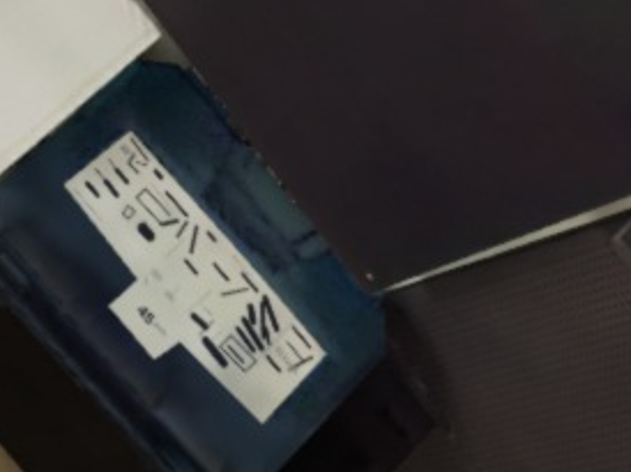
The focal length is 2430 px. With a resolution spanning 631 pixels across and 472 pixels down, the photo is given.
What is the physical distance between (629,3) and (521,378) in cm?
62.1

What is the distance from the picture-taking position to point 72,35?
221.7 centimetres

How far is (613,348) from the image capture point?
7.311ft

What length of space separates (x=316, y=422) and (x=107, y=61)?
0.411 metres

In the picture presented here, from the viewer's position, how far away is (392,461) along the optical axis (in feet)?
8.088

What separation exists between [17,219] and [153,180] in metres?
0.143

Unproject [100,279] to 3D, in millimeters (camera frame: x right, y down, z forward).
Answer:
(-201, 41, 2267)

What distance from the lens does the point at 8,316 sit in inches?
95.88

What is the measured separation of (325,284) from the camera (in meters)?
2.375

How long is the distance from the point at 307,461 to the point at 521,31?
642 millimetres

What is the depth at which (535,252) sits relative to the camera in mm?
2211

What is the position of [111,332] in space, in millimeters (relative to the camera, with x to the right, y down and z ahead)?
(-190, 90, 2264)

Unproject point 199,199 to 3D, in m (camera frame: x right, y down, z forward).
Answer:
(-0.112, -0.035, 2.329)

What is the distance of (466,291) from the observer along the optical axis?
2338 mm

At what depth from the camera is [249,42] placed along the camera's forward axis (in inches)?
86.18

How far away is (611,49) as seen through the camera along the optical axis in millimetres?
1886
